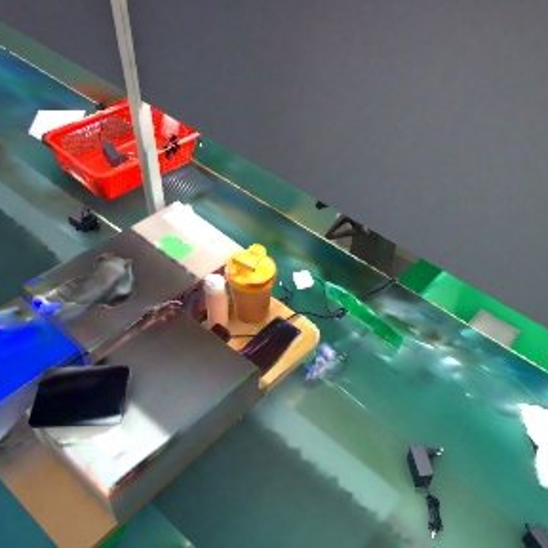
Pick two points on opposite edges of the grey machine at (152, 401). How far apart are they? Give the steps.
Real size ~ 34.4 cm
Edge pixels: (71, 473), (230, 333)
Size in pixels = sqrt((230 - 71)**2 + (473 - 333)**2) = 212 px
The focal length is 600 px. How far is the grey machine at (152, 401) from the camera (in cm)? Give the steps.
Depth = focal length * real size / size in pixels = 600 * 34.4 / 212 = 97.4 cm
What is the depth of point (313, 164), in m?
0.906
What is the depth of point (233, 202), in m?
1.631
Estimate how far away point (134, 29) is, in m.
1.029
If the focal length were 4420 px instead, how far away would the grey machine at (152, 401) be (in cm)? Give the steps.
Depth = focal length * real size / size in pixels = 4420 * 34.4 / 212 = 717.2 cm
